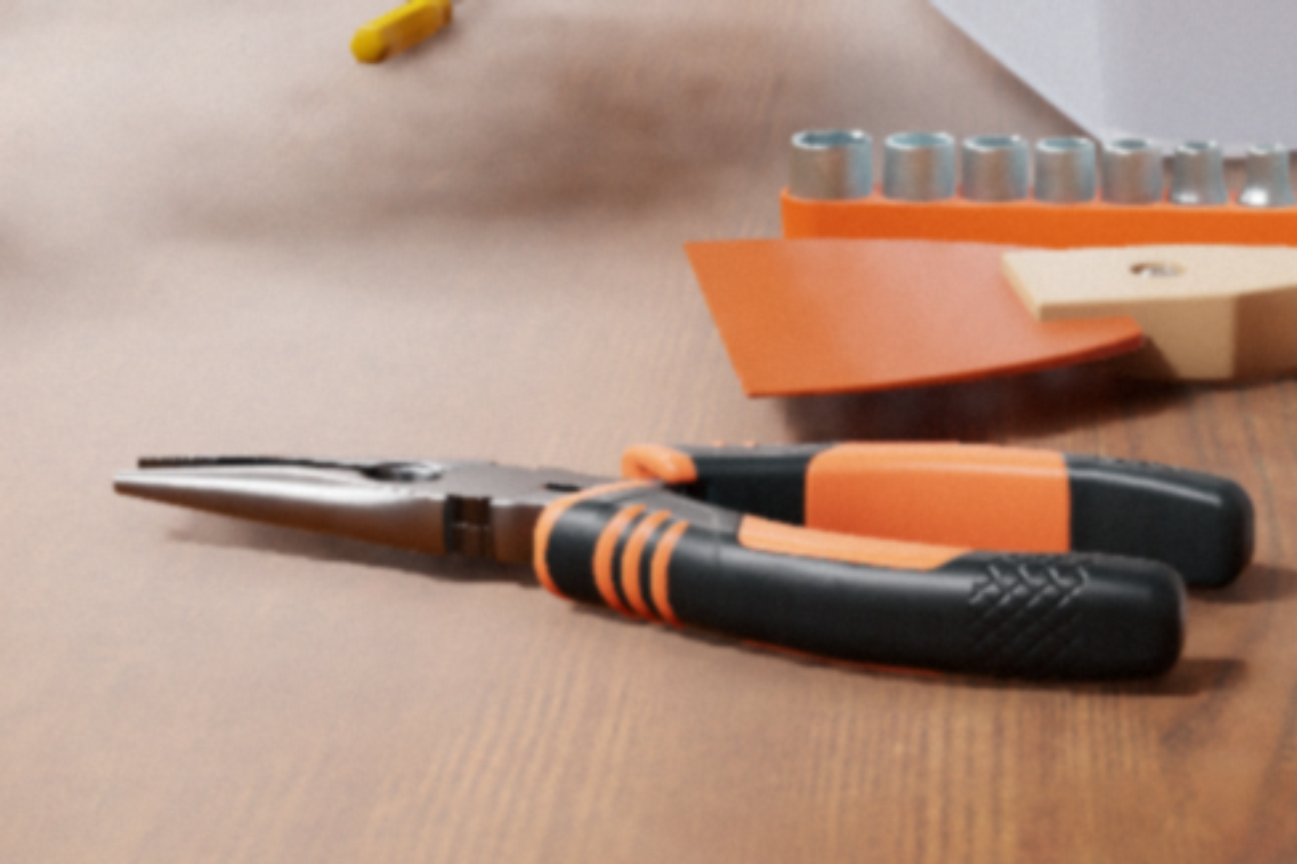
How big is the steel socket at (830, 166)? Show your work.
Real span ≈ 1.5 cm
Endpoints: (790, 166), (871, 166)
Span in pixels = 871 − 790 = 81 px
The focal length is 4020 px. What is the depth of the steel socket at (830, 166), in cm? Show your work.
Depth = focal length × real span ÷ span in pixels = 4020 × 1.5 ÷ 81 = 74.4 cm
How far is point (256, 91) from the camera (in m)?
0.918
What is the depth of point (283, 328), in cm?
71.6
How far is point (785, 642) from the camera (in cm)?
54.1
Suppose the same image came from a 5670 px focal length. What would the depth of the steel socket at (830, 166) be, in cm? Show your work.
Depth = focal length × real span ÷ span in pixels = 5670 × 1.5 ÷ 81 = 105.0 cm
